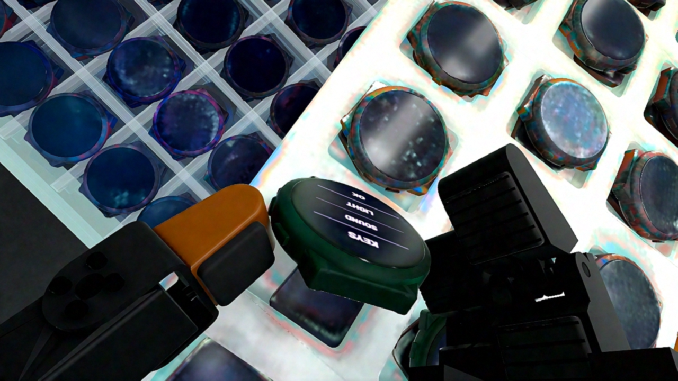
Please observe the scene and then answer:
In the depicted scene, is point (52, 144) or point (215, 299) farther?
point (52, 144)

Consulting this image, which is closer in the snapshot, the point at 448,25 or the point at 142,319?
the point at 142,319

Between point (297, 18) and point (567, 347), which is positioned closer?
point (567, 347)

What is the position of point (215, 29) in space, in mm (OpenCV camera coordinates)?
(-102, -132, 299)

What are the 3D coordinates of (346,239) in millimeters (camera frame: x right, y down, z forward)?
(2, 14, 101)

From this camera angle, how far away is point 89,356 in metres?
0.08

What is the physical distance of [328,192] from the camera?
12.4 centimetres

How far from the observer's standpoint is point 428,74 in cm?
19.9

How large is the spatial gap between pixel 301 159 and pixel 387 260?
3.33 inches

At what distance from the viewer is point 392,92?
183 millimetres

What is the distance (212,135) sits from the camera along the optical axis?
0.952 feet

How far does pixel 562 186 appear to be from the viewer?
0.21m

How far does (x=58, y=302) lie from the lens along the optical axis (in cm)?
7.9

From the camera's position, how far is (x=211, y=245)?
0.09m

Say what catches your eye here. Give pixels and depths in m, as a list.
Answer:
- black watch [399, 155]: 0.178 m

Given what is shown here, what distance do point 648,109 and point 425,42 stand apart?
168 mm

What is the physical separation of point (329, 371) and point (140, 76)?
0.26 metres

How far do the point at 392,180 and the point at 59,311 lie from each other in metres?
0.13
